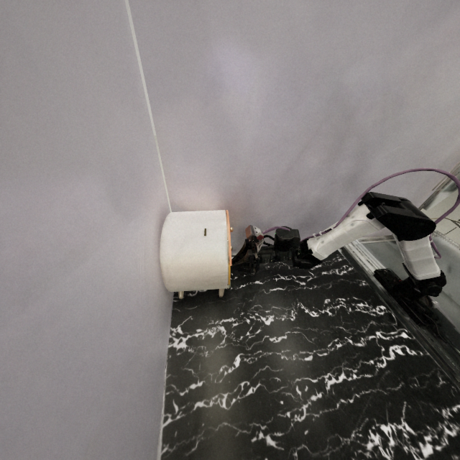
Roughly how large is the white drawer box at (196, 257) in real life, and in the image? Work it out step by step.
Real size ≈ 22.3 cm
Edge pixels: (195, 211), (198, 290)
Apparent size = √((198 - 195)² + (290 - 211)²) = 79 px
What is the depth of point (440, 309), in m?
0.563
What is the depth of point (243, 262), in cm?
53.3
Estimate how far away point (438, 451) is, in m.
0.339
